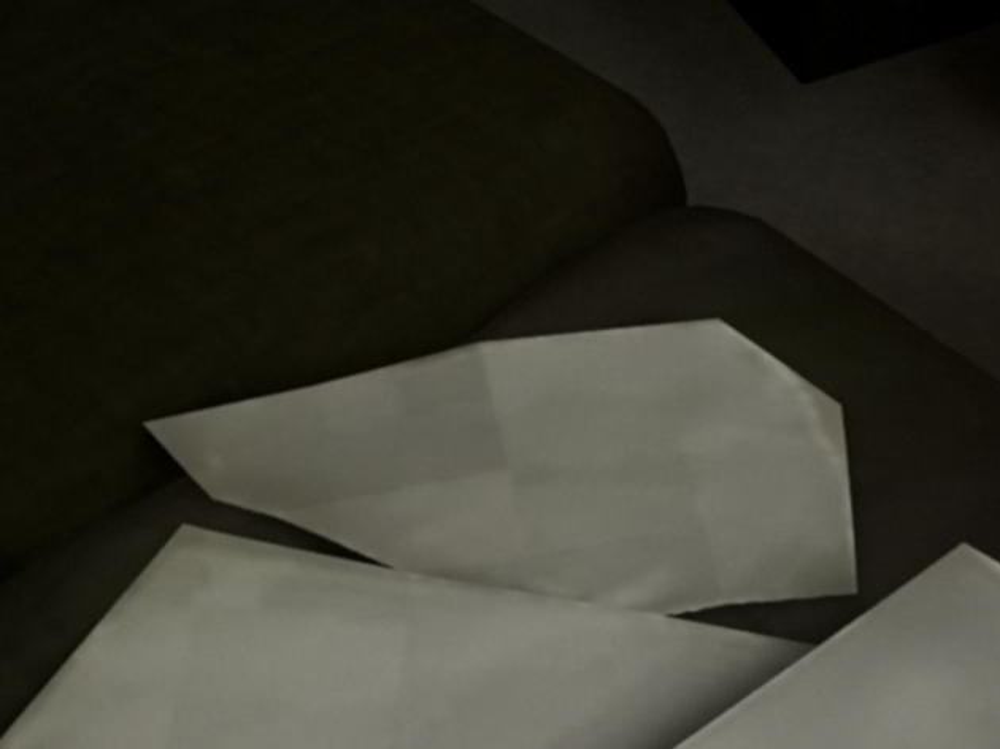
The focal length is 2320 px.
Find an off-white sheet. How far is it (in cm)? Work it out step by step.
Position in the image: (619, 491)
Opposite edges: (253, 510), (845, 451)
Size in pixels = sqrt((845 - 253)**2 + (510 - 451)**2) = 595 px
True size ~ 22.5 cm
Distance from the camera = focal length * true size / size in pixels = 2320 * 22.5 / 595 = 87.7 cm
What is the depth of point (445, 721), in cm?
80.5
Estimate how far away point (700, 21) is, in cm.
175.3
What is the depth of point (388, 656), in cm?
82.3
